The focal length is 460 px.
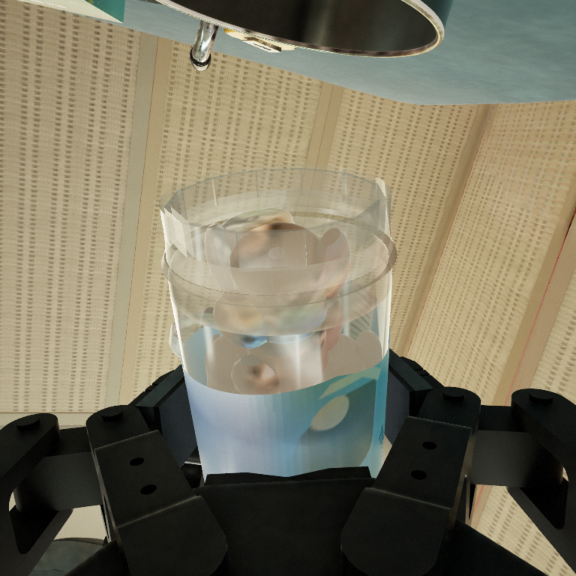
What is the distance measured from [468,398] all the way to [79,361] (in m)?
1.245

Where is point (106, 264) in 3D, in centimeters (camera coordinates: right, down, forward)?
(-44.4, -5.8, 112.6)

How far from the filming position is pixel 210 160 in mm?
1120

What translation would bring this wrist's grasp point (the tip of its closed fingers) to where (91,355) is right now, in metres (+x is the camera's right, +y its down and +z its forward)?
(-0.510, 0.145, 1.044)

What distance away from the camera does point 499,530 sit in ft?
3.317

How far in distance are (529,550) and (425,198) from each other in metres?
0.927

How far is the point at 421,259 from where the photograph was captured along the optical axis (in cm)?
148.9

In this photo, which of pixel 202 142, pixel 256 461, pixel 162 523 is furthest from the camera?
pixel 202 142

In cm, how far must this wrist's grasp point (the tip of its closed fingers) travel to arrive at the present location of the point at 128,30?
104.9

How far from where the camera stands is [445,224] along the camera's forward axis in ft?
4.776

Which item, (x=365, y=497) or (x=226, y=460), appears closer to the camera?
(x=365, y=497)

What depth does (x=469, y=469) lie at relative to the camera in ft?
0.289

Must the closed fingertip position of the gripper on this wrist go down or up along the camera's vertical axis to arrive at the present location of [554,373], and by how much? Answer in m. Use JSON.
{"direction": "down", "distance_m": 0.139}

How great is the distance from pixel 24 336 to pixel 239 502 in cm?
123.3

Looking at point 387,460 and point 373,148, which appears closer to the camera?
point 387,460

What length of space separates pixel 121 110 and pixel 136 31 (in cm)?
16.3

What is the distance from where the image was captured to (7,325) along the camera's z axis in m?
1.110

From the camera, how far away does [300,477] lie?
86 mm

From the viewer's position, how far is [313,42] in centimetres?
11.8

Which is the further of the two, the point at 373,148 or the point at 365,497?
the point at 373,148

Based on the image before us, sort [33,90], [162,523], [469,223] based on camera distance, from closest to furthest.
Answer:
[162,523], [33,90], [469,223]

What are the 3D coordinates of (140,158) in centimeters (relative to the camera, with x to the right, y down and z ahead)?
(-33.9, -29.8, 106.1)

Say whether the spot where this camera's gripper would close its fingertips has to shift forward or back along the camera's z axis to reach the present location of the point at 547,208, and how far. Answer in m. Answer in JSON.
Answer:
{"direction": "forward", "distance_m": 0.797}

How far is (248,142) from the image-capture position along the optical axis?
3.733ft

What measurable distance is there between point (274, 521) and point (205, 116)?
43.88 inches

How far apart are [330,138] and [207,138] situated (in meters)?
0.323

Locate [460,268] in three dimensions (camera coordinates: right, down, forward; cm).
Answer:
(49.2, -5.4, 131.1)
